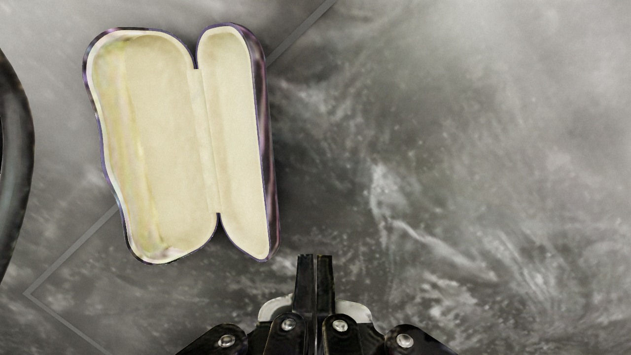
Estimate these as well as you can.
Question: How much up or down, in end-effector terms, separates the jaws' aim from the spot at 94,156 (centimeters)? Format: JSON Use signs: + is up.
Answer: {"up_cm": 1.8}

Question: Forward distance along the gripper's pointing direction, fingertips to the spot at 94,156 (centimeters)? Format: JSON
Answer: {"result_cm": 11.7}

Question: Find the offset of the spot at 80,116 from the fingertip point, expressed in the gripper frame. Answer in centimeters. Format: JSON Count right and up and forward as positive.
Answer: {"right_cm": -16.7, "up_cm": 4.7, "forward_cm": 11.8}

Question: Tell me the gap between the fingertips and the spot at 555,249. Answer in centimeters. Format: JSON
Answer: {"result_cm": 23.2}

